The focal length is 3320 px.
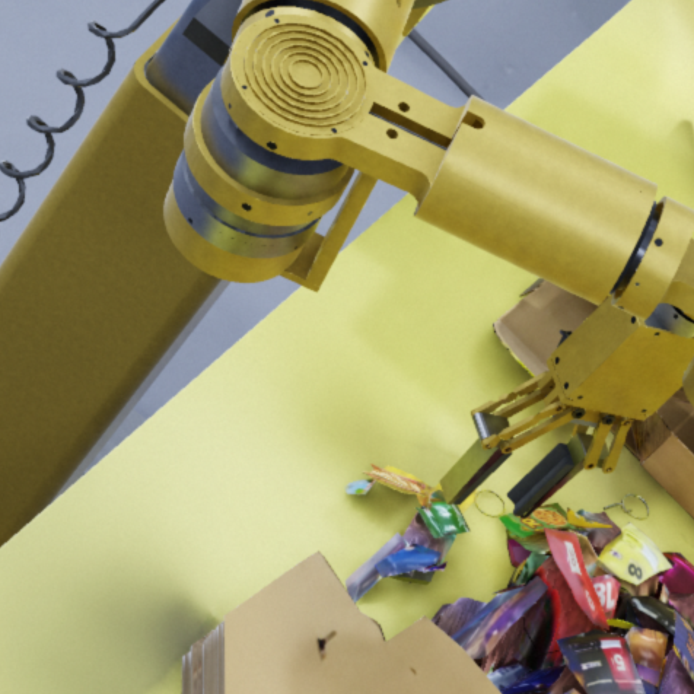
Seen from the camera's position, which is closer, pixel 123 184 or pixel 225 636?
pixel 225 636

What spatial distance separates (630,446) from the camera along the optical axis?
2664 millimetres

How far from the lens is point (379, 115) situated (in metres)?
2.012

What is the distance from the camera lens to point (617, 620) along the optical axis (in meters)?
2.488

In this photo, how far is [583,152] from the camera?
6.565 ft

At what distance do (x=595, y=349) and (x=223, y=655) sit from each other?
34.3 centimetres

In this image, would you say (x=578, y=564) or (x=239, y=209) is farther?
(x=578, y=564)

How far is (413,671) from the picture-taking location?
2.340 metres

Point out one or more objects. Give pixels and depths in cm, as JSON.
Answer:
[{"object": "green packet", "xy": [446, 521], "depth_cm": 251.6}, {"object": "pale yellow packet", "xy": [640, 553], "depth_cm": 253.5}]

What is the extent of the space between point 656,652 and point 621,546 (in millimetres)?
95

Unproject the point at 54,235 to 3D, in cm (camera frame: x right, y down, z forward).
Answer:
(-24.6, -9.4, 279.1)

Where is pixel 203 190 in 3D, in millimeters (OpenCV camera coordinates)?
(-89, -97, 2048)

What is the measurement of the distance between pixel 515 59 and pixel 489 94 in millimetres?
73

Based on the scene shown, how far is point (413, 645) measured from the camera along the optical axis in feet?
7.714

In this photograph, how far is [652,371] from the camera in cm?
237.5

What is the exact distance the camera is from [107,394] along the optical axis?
113.53 inches

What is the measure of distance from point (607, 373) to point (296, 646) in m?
0.295

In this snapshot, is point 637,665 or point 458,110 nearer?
point 458,110
